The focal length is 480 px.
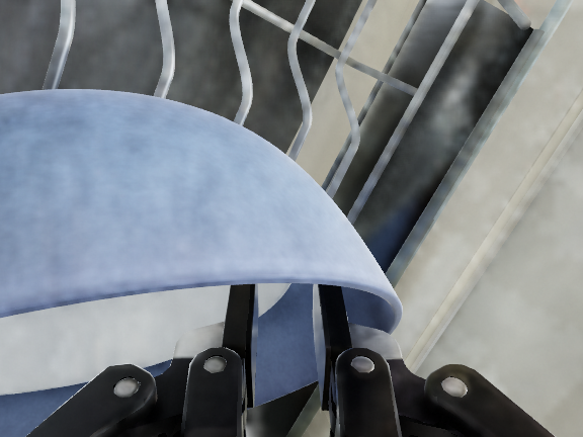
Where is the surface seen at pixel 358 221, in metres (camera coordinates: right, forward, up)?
(0.031, 0.228, -0.001)

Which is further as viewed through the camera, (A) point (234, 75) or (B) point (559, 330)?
(B) point (559, 330)

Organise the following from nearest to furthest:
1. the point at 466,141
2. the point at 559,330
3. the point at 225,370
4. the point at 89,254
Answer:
the point at 89,254
the point at 225,370
the point at 466,141
the point at 559,330

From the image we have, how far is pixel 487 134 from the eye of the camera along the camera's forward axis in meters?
0.187

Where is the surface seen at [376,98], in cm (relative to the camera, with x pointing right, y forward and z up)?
(4.0, 22.9, 5.7)

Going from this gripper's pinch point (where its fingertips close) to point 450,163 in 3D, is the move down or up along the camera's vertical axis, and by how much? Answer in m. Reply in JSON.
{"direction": "up", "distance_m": 0.045}

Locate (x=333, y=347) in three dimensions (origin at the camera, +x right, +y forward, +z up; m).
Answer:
(0.010, 0.115, -0.031)

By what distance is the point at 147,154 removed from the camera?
82 mm

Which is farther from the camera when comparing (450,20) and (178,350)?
(450,20)

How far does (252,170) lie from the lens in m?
0.093

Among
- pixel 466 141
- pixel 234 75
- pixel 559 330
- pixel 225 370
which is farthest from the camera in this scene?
pixel 559 330

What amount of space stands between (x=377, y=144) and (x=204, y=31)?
91mm

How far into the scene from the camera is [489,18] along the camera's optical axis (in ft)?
0.642

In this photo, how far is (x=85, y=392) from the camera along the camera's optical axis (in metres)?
0.098

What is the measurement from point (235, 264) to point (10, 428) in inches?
6.44

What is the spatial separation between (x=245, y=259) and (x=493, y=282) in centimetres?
27.7

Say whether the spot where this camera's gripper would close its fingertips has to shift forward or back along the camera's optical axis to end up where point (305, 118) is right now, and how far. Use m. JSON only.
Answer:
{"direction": "forward", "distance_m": 0.033}

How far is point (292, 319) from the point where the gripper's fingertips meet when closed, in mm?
44

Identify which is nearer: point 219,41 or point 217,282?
point 217,282

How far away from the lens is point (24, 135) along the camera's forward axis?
0.079m

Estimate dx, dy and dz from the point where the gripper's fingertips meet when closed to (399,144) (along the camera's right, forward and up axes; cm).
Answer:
(5.0, 6.6, 5.5)

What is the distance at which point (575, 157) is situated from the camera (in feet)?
0.944

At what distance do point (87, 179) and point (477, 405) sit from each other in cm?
8.5

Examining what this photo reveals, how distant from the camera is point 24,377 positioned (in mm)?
185

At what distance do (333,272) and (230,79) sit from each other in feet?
0.526

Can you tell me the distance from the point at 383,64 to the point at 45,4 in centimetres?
20.2

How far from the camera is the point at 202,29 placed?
20.4 cm
